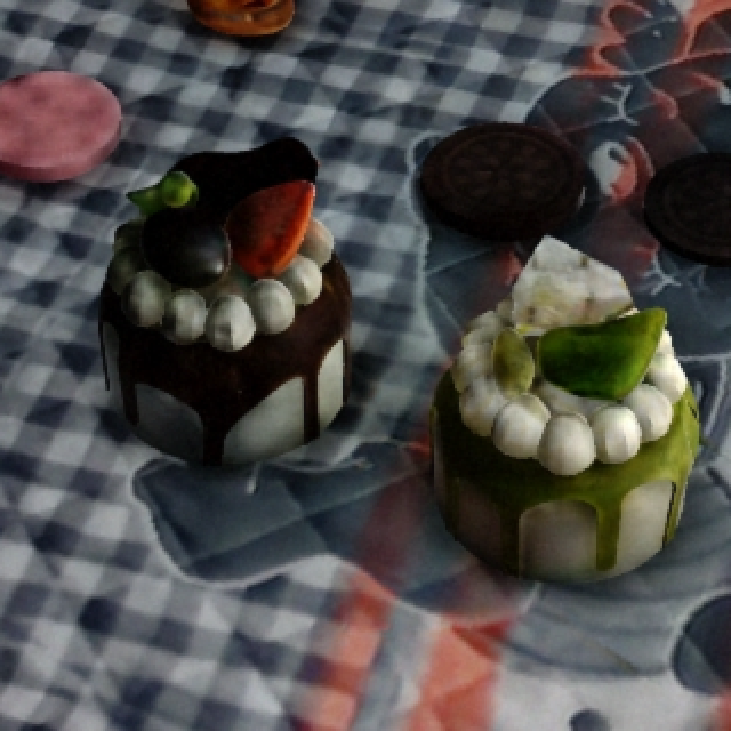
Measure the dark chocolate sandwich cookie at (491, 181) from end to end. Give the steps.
Actual span ≈ 4.8 cm
Edges: (420, 181), (584, 181)
Span in pixels = 584 - 420 = 164 px
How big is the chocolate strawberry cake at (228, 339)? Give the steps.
Actual span ≈ 8.4 cm
Edges: (195, 153), (250, 463)
Span in pixels = √((250 - 195)² + (463 - 153)²) = 315 px
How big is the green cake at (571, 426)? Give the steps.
Actual span ≈ 7.5 cm
Edges: (500, 570), (632, 306)
Span in pixels = √((632 - 500)² + (570 - 306)²) = 295 px
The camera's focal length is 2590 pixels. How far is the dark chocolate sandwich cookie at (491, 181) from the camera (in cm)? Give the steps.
Distance from the camera = focal length · actual span / span in pixels = 2590 · 4.8 / 164 = 75.8 cm
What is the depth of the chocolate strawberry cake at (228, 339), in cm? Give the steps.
Distance from the camera = focal length · actual span / span in pixels = 2590 · 8.4 / 315 = 69.1 cm
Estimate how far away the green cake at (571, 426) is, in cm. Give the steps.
Distance from the camera = focal length · actual span / span in pixels = 2590 · 7.5 / 295 = 65.8 cm
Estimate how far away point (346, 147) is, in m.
0.781
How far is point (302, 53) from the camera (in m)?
0.812
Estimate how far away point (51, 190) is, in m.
0.775
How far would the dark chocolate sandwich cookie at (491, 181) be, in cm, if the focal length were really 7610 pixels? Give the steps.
Distance from the camera = focal length · actual span / span in pixels = 7610 · 4.8 / 164 = 222.7 cm
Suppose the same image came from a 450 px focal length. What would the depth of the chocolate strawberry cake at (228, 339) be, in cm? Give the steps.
Distance from the camera = focal length · actual span / span in pixels = 450 · 8.4 / 315 = 12.0 cm
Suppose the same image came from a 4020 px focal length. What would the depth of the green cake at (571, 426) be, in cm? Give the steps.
Distance from the camera = focal length · actual span / span in pixels = 4020 · 7.5 / 295 = 102.2 cm
